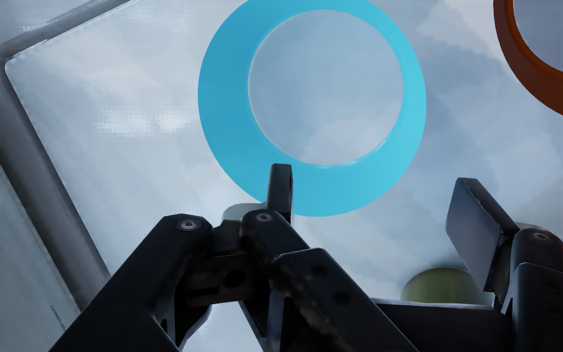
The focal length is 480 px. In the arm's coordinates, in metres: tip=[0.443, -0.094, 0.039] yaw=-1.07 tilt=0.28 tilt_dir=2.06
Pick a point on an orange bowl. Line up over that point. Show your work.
Orange bowl: pixel (551, 96)
Going straight down, the gripper lands at: (393, 110)
Gap right in the picture: about 0.070 m
Gap up in the picture: about 0.026 m
Picture right, in the arm's axes = (cos(yaw), sin(yaw)) = (cos(-1.07), sin(-1.07)) = (0.480, -0.877)
Picture up, in the arm's axes = (-sin(yaw), cos(yaw)) = (0.877, 0.480)
Move = gap right * picture right + gap up * picture up = 0.070 * (0.480, -0.877) + 0.026 * (0.877, 0.480) = (0.056, -0.049) m
New position = tip + move = (0.443, -0.094) + (0.056, -0.049) = (0.499, -0.143) m
Length of the move = sqrt(0.056^2 + (-0.049)^2) = 0.074 m
Lined up already (within 0.02 m)? 0.074 >= 0.02, so no
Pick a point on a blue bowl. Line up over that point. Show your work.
Blue bowl: pixel (314, 190)
Going straight down, the gripper lands at: (393, 110)
Gap right in the picture: about -0.035 m
Gap up in the picture: about -0.048 m
Picture right, in the arm's axes = (cos(yaw), sin(yaw)) = (cos(-1.07), sin(-1.07)) = (0.480, -0.877)
Picture up, in the arm's axes = (-sin(yaw), cos(yaw)) = (0.877, 0.480)
Move = gap right * picture right + gap up * picture up = -0.035 * (0.480, -0.877) + (-0.048) * (0.877, 0.480) = (-0.059, 0.008) m
New position = tip + move = (0.443, -0.094) + (-0.059, 0.008) = (0.384, -0.086) m
Length of the move = sqrt((-0.059)^2 + 0.008^2) = 0.060 m
Lined up already (within 0.02 m)? 0.060 >= 0.02, so no
